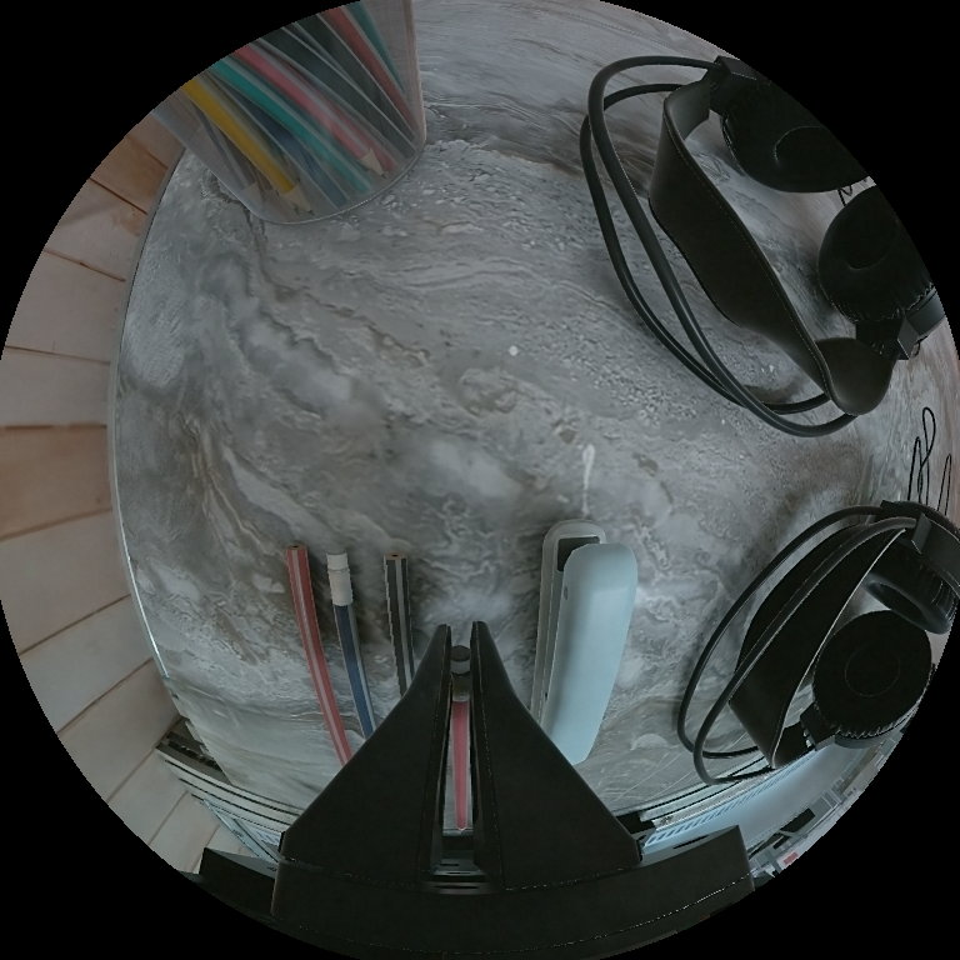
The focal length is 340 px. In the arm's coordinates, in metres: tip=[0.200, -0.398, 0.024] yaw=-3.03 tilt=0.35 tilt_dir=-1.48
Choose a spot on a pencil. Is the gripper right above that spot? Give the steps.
Pencil: at (401, 596)
Going straight down, the gripper lands at: (460, 606)
Offset right in the image: about -0.020 m
Offset up in the image: about 0.007 m
Image right, in the arm's axes = (cos(yaw), sin(yaw)) = (cos(-3.03), sin(-3.03)) = (-0.994, -0.111)
Image up, in the arm's axes = (-sin(yaw), cos(yaw)) = (0.111, -0.994)
Move = offset right * image right + offset up * image up = -0.020 * (-0.994, -0.111) + 0.007 * (0.111, -0.994) = (0.021, -0.005) m
Target = tip + move = (0.200, -0.398) + (0.021, -0.005) = (0.221, -0.403) m
Length of the move = sqrt(0.021^2 + (-0.005)^2) = 0.022 m
Lined up (within 0.02 m)? 0.022 >= 0.02, so no
